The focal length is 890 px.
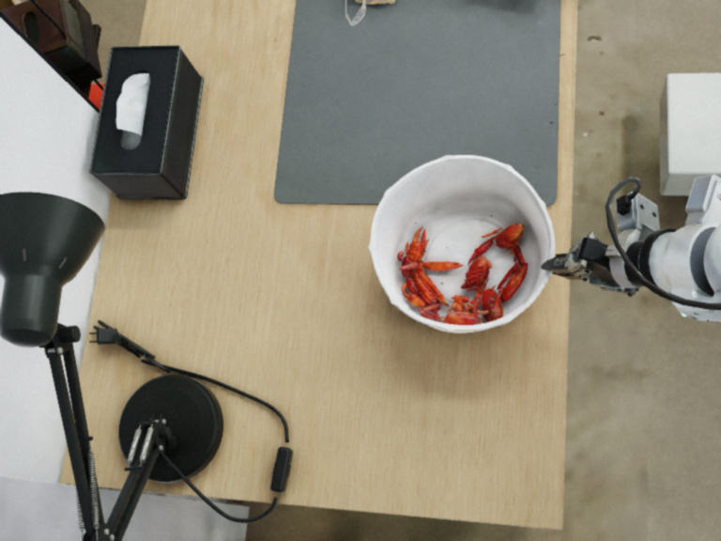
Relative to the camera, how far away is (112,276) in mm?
1305

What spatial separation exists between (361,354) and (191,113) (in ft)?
1.48

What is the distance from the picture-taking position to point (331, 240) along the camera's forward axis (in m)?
1.26

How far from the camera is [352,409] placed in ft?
3.88

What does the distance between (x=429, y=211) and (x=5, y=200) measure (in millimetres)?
574

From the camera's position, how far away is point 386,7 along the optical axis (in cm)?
134.9

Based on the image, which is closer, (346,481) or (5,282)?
(5,282)

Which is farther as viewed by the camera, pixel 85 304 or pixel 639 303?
pixel 639 303

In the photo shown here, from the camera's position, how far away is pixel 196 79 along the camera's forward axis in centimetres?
134.9

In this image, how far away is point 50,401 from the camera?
3.974 feet

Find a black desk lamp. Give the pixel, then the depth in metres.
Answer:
(167, 440), 1.163 metres

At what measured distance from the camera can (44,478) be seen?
1.20 meters

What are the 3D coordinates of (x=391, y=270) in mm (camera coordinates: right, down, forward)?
(41, -1, 1180)

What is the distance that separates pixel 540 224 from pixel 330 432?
15.22 inches

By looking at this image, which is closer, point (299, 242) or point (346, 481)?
point (346, 481)

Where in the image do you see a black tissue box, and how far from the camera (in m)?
(130, 167), 1.243 m

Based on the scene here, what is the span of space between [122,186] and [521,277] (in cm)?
58.6

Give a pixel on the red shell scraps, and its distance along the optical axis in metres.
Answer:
(479, 270), 1.154 metres

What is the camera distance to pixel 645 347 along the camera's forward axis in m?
1.86

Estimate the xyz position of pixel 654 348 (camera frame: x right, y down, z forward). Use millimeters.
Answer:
(614, 163, 1853)
